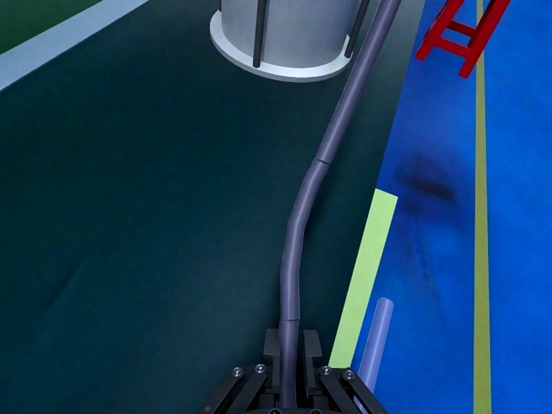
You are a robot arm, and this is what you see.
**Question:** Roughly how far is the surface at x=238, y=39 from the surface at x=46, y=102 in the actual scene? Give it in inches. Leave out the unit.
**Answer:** 7.3

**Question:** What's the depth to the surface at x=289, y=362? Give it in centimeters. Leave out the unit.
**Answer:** 15.5

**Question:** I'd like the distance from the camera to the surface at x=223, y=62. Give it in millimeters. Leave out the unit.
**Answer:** 337

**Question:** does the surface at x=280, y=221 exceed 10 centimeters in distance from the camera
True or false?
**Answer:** True

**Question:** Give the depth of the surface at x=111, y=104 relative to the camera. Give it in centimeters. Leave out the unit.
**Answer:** 27.8

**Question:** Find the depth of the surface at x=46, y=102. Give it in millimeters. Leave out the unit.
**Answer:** 269

